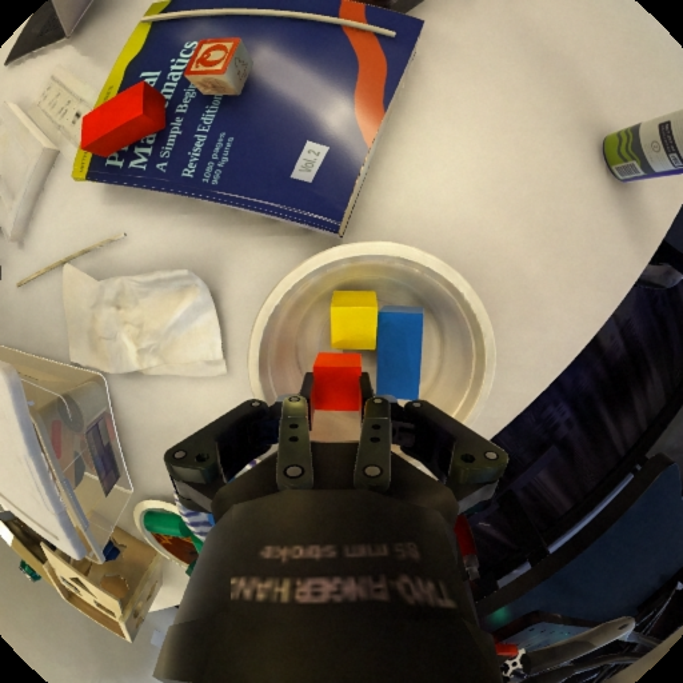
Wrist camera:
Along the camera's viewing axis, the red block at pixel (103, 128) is 13 centimeters out.
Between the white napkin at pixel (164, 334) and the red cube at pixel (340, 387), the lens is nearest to the red cube.
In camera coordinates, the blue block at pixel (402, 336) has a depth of 20 centimeters.
